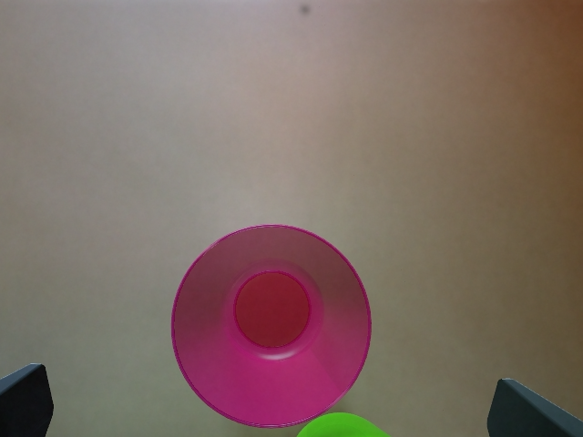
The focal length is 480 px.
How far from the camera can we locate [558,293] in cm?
27.5

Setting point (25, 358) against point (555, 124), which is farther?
point (555, 124)

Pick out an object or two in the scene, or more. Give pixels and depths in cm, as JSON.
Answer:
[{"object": "pink plastic cup", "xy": [246, 355], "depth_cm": 25.9}]

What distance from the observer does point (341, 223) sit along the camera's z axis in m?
0.275

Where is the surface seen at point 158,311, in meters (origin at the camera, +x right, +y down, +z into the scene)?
(-0.075, 0.052, 0.266)

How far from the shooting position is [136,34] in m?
0.285

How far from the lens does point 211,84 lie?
0.928ft

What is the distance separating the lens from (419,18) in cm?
29.3

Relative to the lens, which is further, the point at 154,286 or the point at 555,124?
the point at 555,124

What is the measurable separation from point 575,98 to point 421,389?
19.4cm

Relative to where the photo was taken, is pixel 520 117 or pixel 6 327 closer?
pixel 6 327

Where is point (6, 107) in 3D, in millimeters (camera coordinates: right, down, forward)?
(-167, -65, 277)

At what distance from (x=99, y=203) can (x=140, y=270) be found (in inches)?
1.80

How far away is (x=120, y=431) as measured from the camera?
0.843ft

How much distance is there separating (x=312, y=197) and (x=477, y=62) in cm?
13.0

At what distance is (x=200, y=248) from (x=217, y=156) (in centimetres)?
5.4

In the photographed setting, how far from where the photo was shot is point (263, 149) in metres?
0.279

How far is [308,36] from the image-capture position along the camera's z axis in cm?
28.9
